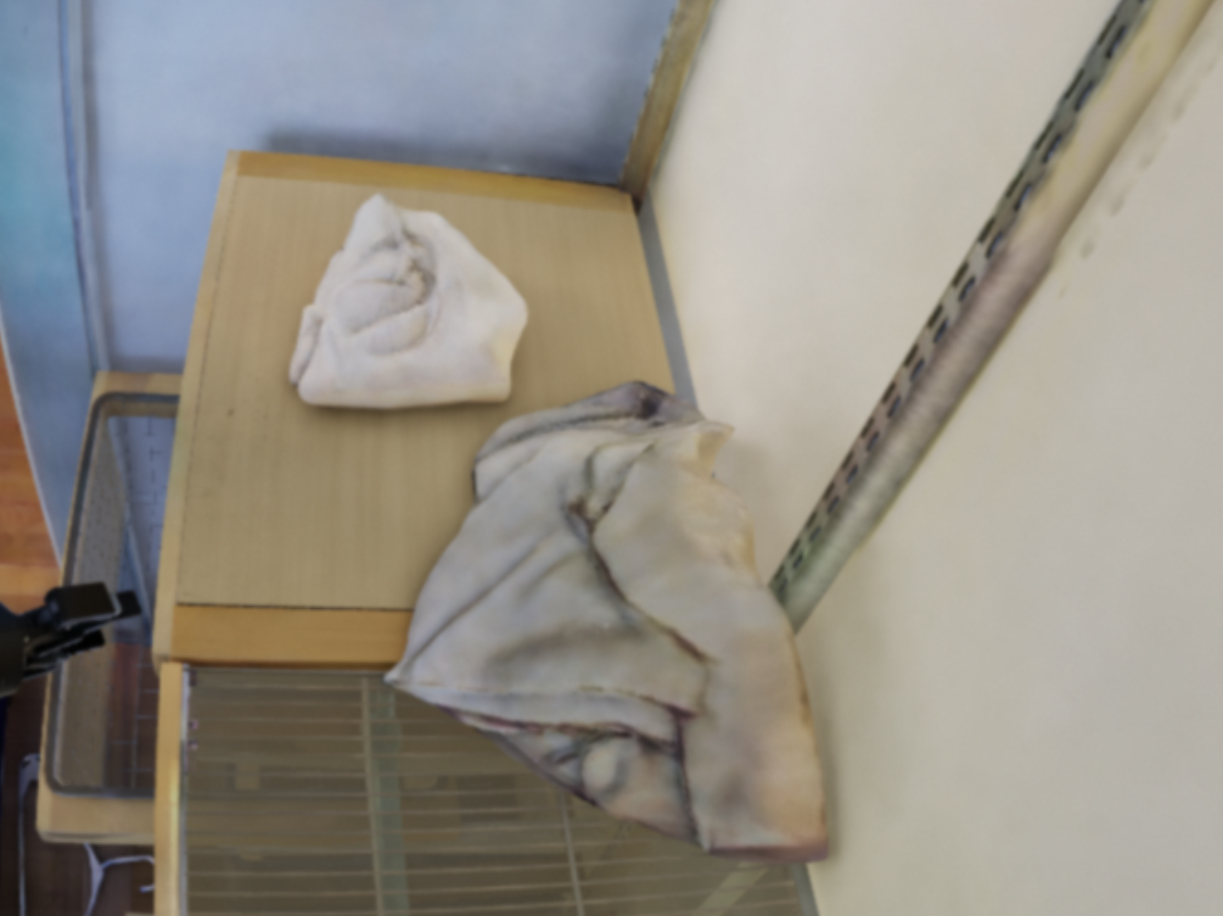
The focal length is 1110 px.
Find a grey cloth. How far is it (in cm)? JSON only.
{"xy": [562, 544], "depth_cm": 78.1}
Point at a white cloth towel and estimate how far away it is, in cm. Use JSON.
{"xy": [373, 294], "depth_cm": 89.1}
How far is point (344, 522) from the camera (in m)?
0.82
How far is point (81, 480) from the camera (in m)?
1.11
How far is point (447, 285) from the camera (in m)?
0.92
